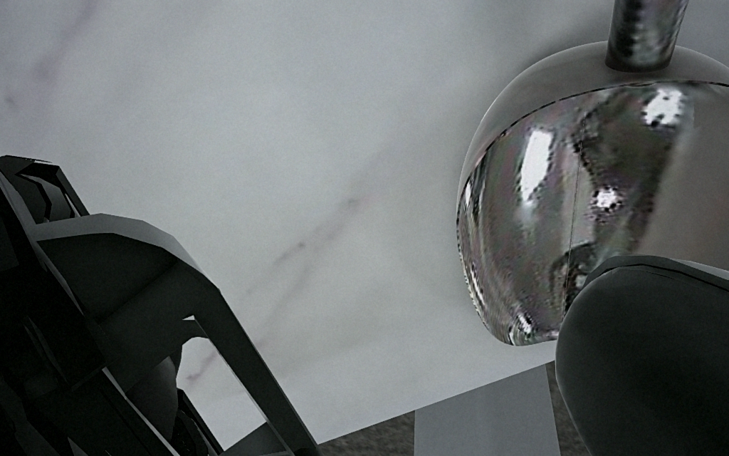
range to point (668, 265) (cm) = 7.8
point (335, 120) distance from lens (cm) = 24.9
point (665, 248) camera range (cm) = 26.3
estimated depth of point (231, 74) (cm) = 23.9
point (63, 153) distance from point (335, 120) (cm) = 12.4
point (396, 279) vs point (85, 19) farther = point (396, 279)
Euclidean point (231, 74)–point (665, 248) (cm) = 19.5
